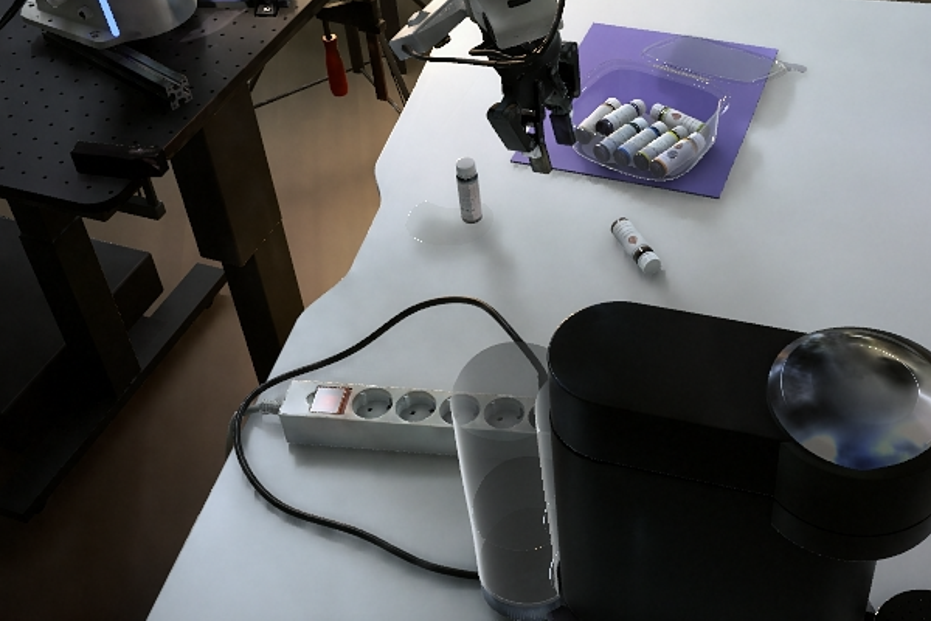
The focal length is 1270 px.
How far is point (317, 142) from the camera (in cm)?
283.4
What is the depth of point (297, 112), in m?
2.920
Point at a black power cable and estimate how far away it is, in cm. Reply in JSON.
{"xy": [443, 570], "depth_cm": 109.5}
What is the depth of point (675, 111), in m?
1.552
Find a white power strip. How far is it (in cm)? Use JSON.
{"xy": [368, 423], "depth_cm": 118.2}
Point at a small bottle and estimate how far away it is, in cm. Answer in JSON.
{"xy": [627, 236], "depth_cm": 139.1}
